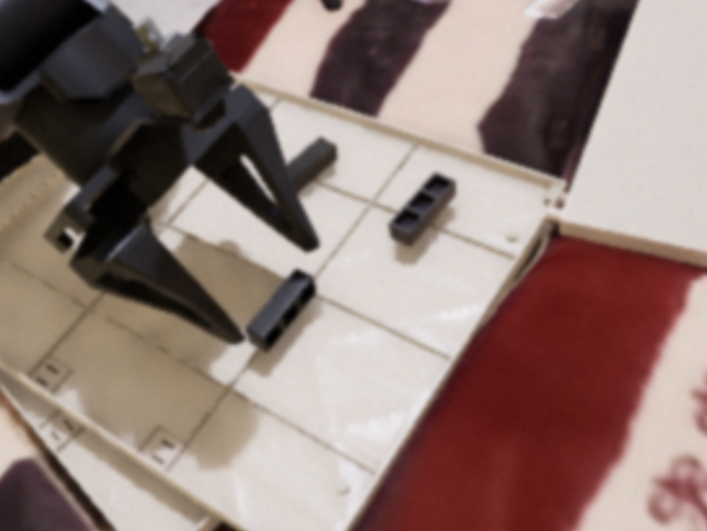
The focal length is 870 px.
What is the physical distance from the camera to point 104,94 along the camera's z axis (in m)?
0.36

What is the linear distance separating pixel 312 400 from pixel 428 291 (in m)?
0.08

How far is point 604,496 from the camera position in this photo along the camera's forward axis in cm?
37.6

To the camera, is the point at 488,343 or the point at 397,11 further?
the point at 397,11

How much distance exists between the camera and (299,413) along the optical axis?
421 mm

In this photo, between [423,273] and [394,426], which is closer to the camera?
[394,426]

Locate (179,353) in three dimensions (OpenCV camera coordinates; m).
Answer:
(-0.090, 0.046, 0.449)

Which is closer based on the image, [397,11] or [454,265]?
[454,265]

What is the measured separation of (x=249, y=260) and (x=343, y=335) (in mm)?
74

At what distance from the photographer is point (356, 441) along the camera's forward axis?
1.343ft

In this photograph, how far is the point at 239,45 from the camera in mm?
617

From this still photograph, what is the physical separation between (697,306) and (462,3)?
0.880 feet

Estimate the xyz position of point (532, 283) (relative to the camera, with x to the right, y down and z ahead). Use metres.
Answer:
(0.087, 0.008, 0.447)

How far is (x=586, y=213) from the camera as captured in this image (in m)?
0.46

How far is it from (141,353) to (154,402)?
32 mm

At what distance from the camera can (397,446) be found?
1.302 feet

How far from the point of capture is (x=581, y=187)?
46.5 cm
